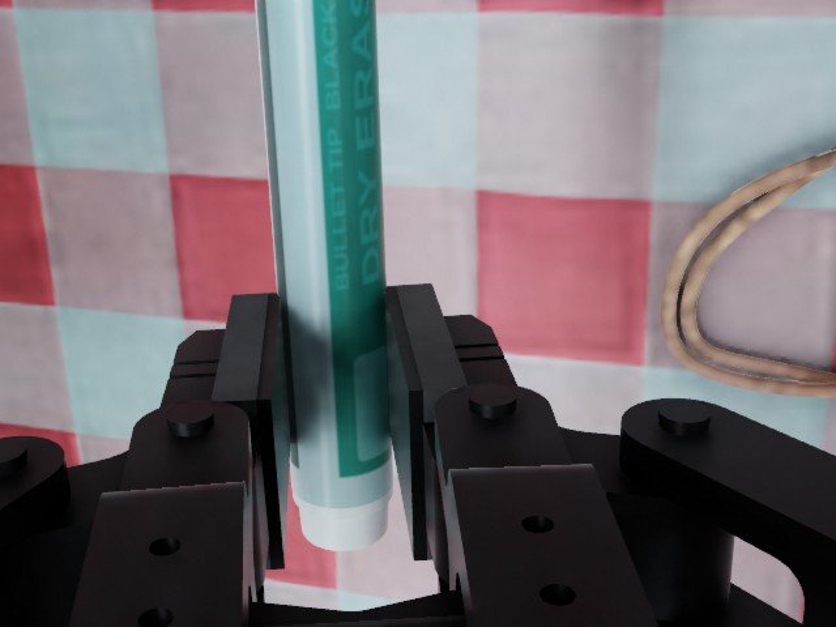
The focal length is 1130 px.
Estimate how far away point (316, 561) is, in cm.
32.4
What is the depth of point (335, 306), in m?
0.148
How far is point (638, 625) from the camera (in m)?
0.075
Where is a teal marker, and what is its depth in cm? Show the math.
Position in the image: (345, 269)
Edge pixels: (275, 276), (385, 271)
Span in the image = sqrt((385 - 275)^2 + (276 - 271)^2) = 110 px
Real span ≈ 1.5 cm
Depth = focal length * real span / span in the image = 1130 * 1.5 / 110 = 15.4 cm
